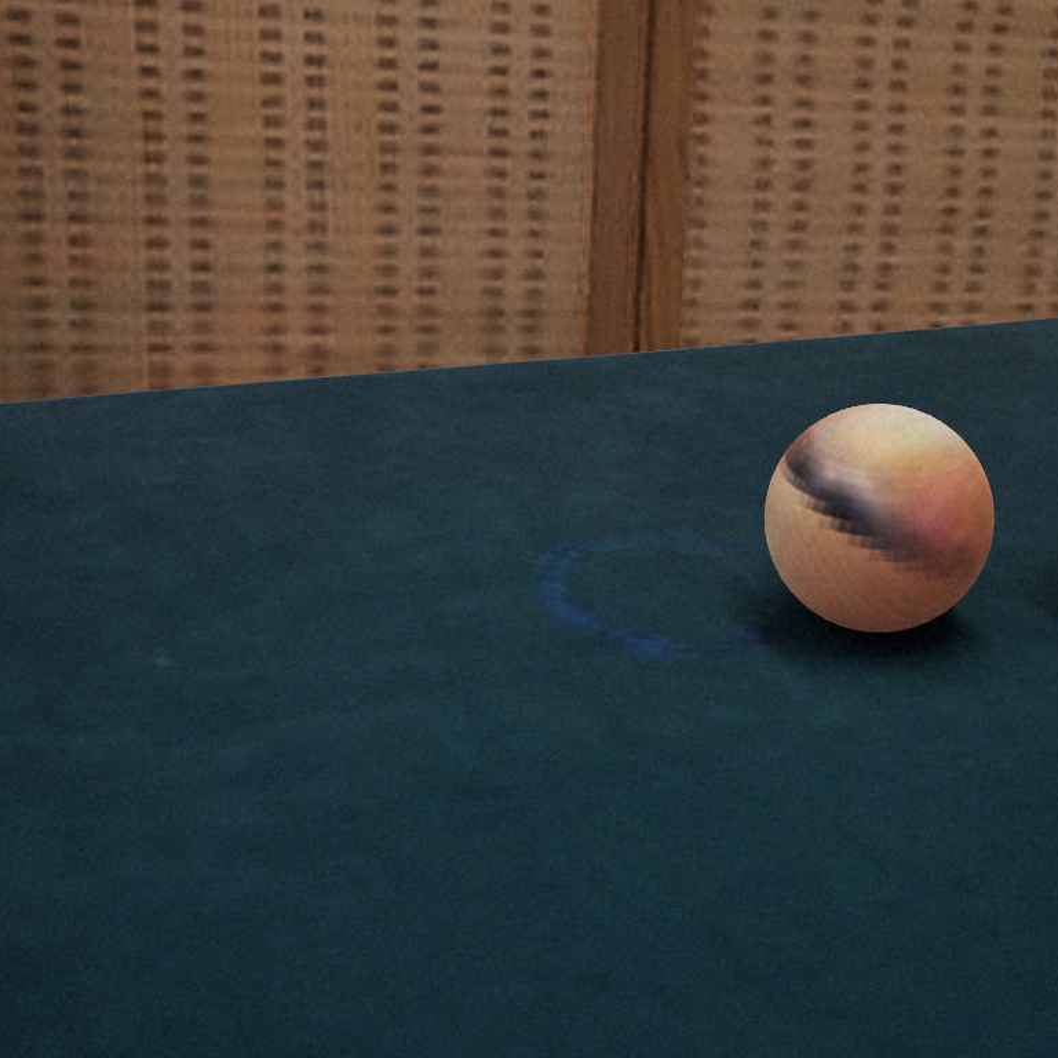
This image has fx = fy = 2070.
Would a 10 cm slot accommodate the cream-orange ball widthwise? Yes.
